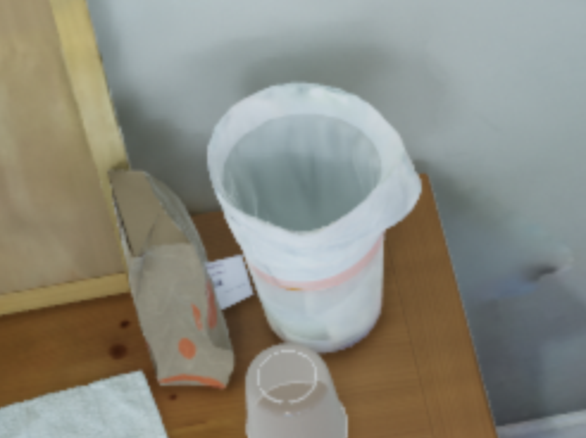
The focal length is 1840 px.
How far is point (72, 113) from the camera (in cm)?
228.6
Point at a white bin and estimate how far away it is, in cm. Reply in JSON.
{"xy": [310, 170], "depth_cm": 239.7}
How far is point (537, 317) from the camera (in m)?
2.952
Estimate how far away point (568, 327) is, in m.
2.983
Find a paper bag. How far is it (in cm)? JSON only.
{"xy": [191, 298], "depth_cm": 229.9}
